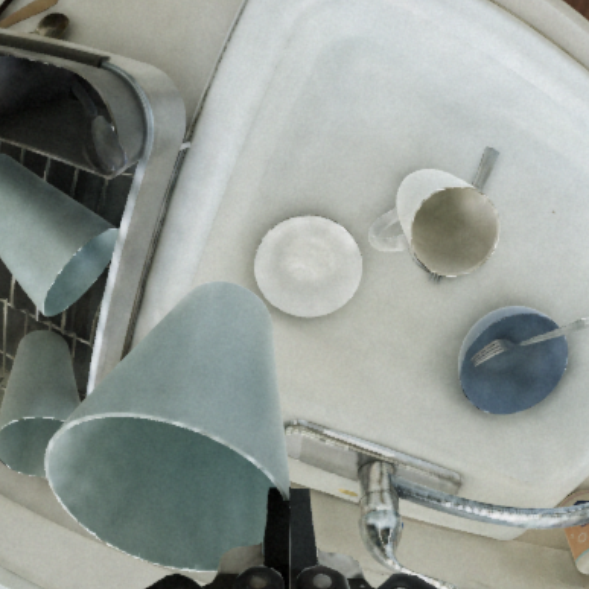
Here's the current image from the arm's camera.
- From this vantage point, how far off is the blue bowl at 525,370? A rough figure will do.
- 61cm
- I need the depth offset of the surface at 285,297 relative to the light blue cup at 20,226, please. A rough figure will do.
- 31cm
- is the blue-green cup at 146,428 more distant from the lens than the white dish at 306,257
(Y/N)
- N
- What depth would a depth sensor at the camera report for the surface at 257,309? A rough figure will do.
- 22cm
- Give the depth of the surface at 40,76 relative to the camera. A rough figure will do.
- 24cm
